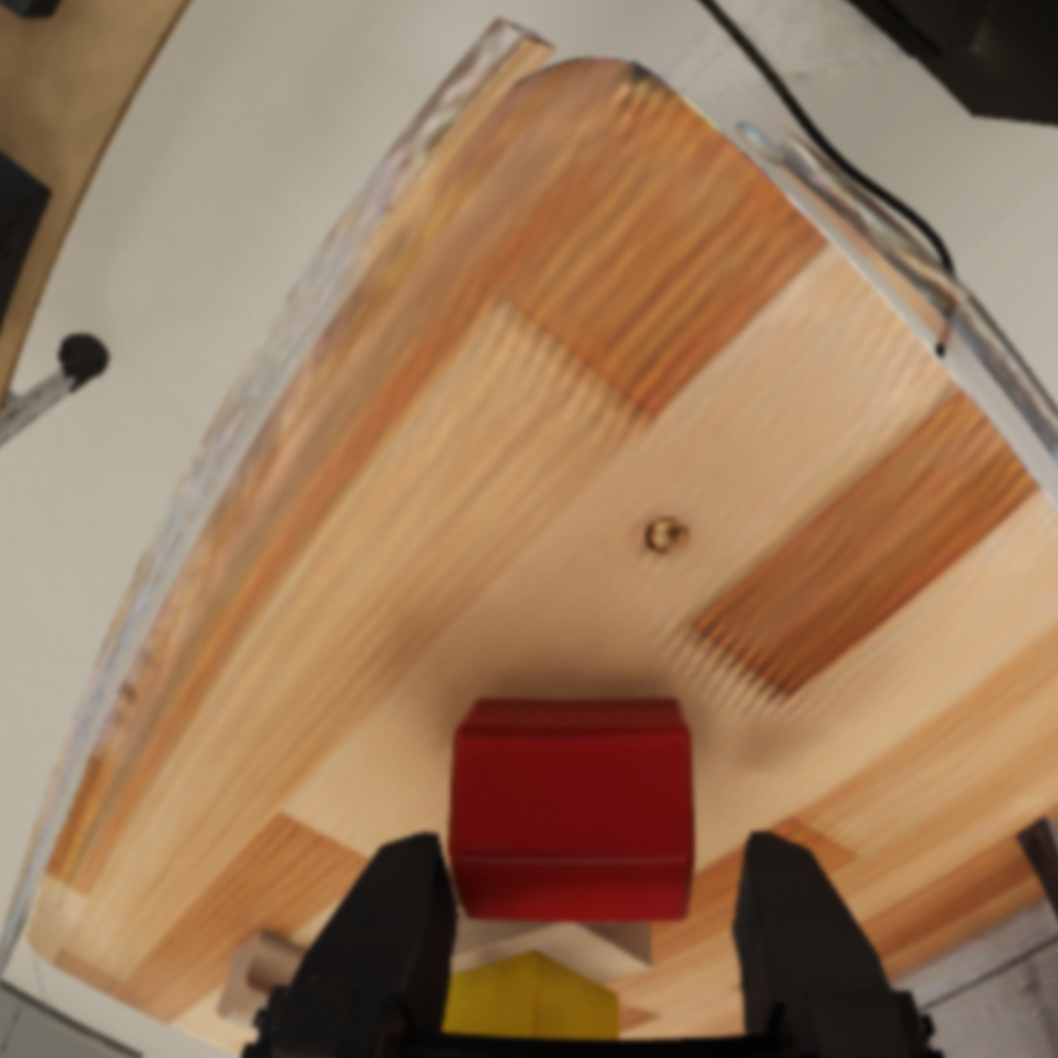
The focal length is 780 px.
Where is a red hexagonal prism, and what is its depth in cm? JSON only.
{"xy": [539, 768], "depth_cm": 12.5}
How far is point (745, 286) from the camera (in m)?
0.108
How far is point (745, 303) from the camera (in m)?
0.109
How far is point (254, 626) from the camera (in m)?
0.142
